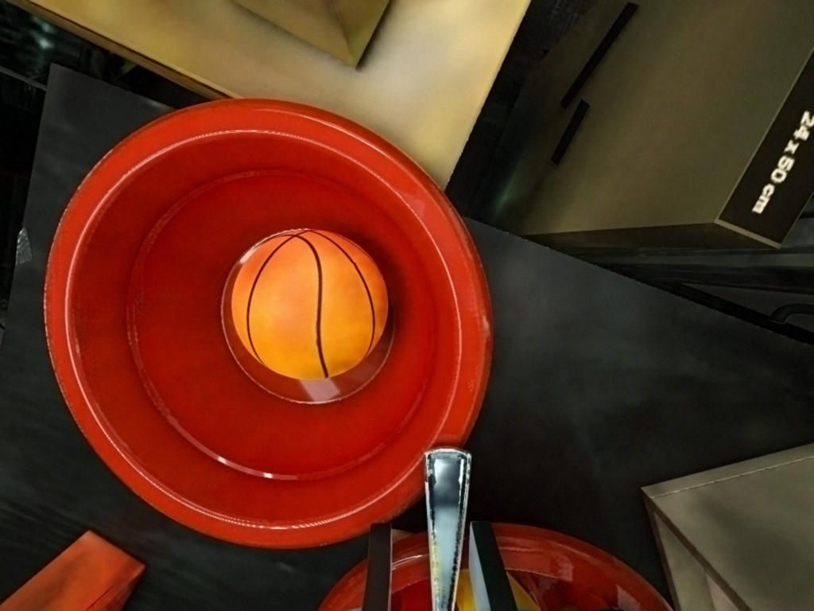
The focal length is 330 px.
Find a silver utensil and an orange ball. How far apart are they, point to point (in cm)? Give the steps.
Silver utensil: at (447, 467), depth ≈ 12.0 cm
Orange ball: at (315, 325), depth ≈ 11.1 cm
Offset in the image plane ≈ 6.9 cm
Depth offset = 12.0 − 11.1 = 0.9 cm
Distance = √(offset in the image plane² + depth offset²) = √(6.9² + 0.9²) = 7.0 cm
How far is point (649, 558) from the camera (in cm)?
18.2
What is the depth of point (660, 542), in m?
0.174
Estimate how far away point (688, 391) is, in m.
0.168
